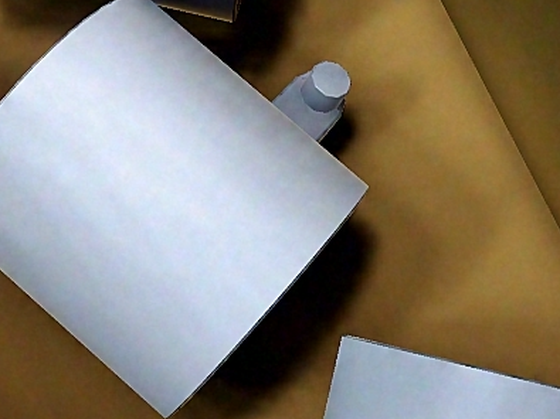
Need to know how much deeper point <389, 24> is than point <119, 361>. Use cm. around 5 cm
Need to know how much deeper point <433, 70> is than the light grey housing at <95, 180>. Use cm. around 6 cm
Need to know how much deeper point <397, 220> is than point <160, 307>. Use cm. around 6 cm
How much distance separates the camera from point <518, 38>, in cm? around 21 cm
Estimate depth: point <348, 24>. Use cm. around 23 cm
